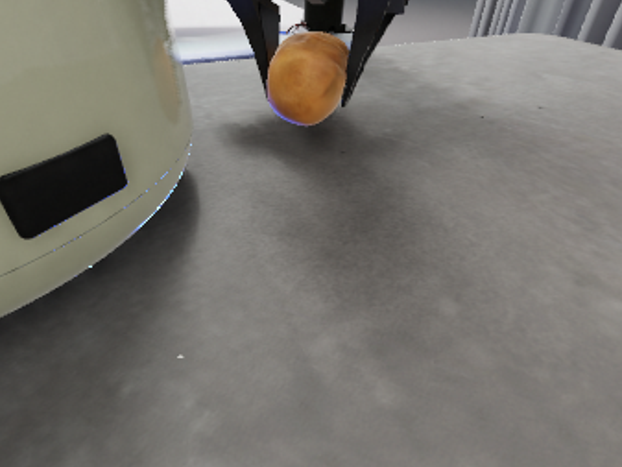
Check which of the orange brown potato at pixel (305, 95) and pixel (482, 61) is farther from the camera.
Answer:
In terms of distance to the camera, between the orange brown potato at pixel (305, 95) and pixel (482, 61) the larger belongs to pixel (482, 61).
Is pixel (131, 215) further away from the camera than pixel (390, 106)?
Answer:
No
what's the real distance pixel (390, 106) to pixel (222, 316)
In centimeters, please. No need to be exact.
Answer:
Going straight from pixel (390, 106) to pixel (222, 316) covers 26 cm.
